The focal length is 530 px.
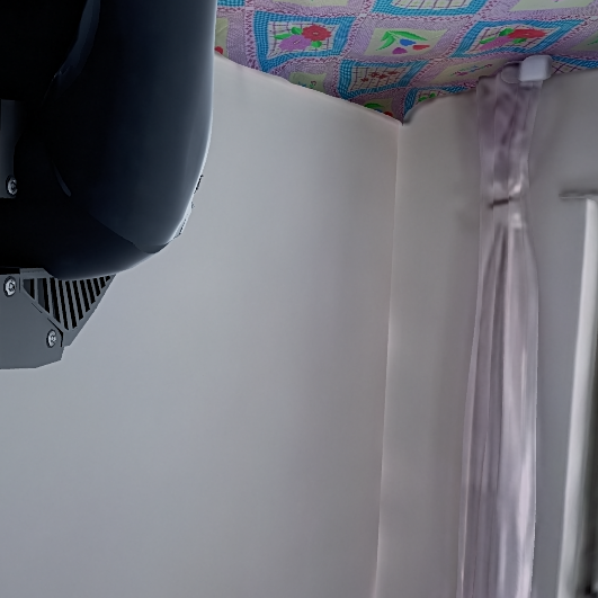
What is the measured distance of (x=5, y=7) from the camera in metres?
0.135

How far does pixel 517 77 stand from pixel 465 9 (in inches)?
14.92

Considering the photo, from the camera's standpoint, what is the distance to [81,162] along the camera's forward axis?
13.8 centimetres

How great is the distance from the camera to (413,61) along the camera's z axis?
1.384 metres

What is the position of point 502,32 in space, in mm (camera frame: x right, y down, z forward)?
(466, -612, 1205)

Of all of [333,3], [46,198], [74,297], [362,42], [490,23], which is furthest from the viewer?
[362,42]

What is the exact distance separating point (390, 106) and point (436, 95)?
5.71 inches

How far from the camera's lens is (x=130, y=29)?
14.2 cm

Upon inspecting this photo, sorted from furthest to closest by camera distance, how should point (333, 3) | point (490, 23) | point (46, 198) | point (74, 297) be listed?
point (490, 23) → point (333, 3) → point (74, 297) → point (46, 198)

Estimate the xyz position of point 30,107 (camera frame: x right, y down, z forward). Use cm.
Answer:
(-7.1, -5.1, 13.7)

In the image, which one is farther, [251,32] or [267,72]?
[267,72]

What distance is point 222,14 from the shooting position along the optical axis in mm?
1118

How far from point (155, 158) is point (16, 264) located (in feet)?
0.162

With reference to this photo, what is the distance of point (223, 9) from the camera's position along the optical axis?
3.600 ft

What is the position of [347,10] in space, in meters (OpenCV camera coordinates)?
(0.100, -0.602, 1.086)

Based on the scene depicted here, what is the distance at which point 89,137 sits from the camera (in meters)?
0.139

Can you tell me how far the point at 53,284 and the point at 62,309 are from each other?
0.011 metres

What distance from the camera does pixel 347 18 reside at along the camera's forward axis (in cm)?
112.5

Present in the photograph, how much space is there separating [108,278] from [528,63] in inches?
58.07

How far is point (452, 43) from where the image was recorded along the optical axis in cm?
126.0

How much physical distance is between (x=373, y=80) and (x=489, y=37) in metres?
0.372

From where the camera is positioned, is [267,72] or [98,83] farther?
[267,72]
